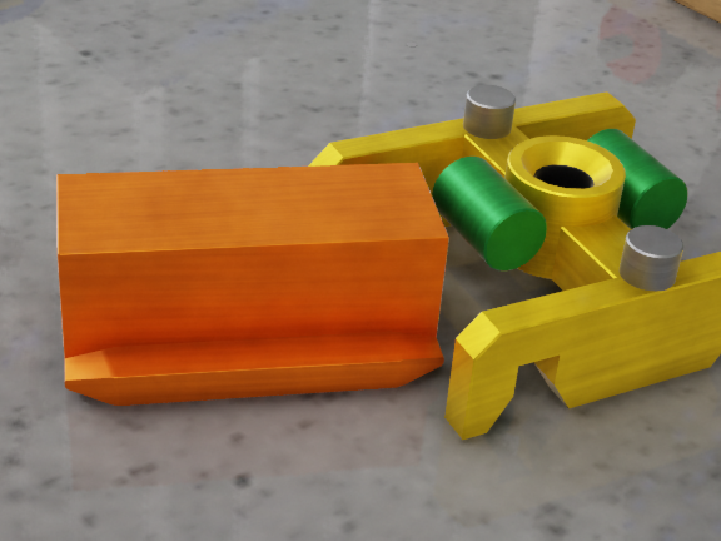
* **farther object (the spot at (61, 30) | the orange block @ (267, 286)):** spot at (61, 30)
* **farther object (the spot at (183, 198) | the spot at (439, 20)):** spot at (439, 20)
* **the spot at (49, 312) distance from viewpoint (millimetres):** 232
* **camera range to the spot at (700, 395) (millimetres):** 226
